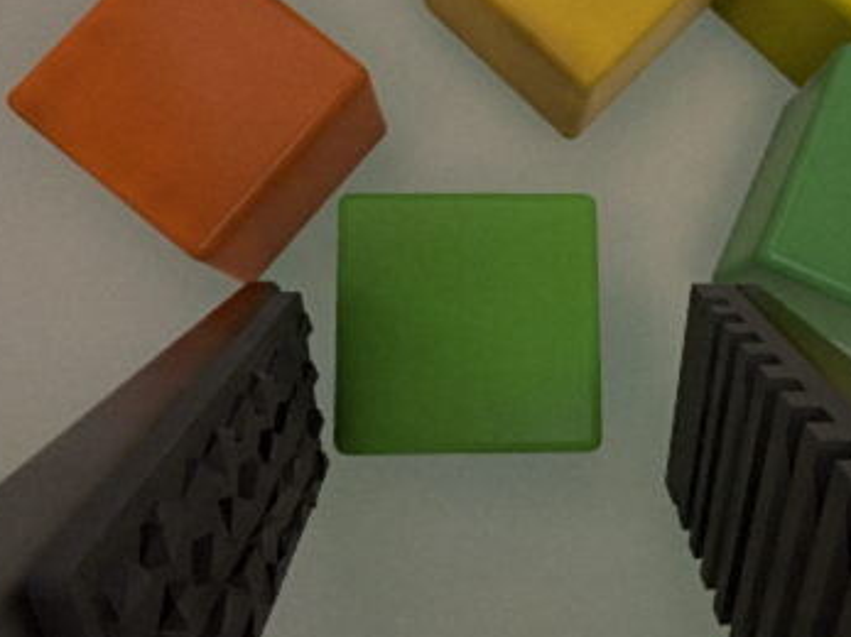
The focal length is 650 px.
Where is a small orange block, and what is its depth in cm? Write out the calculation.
Pixel: (131, 94)
Edge pixels: (123, 202), (286, 5)
Size in the image = sqrt((286 - 123)^2 + (202 - 5)^2) = 256 px
Real size ≈ 2.8 cm
Distance = focal length * real size / size in the image = 650 * 2.8 / 256 = 7.1 cm
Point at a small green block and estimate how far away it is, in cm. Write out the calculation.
Pixel: (518, 314)
Edge pixels: (335, 324), (600, 324)
Size in the image = 600 - 335 = 265 px
Real size ≈ 2.8 cm
Distance = focal length * real size / size in the image = 650 * 2.8 / 265 = 6.9 cm
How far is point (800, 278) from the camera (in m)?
0.072
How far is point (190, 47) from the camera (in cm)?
7.2
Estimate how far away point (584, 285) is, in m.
0.071
